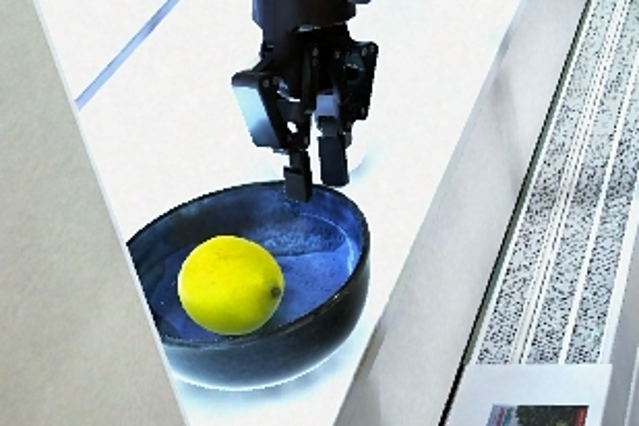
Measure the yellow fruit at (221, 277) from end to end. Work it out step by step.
Real size: about 6.8 cm
Edges: (194, 250), (266, 322)
Apparent size = sqrt((266 - 194)^2 + (322 - 250)^2) = 102 px
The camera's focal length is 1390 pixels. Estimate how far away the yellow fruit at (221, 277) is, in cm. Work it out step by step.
Distance = focal length * real size / apparent size = 1390 * 6.8 / 102 = 92.7 cm
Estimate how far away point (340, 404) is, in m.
0.875
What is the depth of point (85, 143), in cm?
65.8
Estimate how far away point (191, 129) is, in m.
1.301
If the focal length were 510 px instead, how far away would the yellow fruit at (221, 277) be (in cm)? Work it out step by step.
Distance = focal length * real size / apparent size = 510 * 6.8 / 102 = 34.0 cm
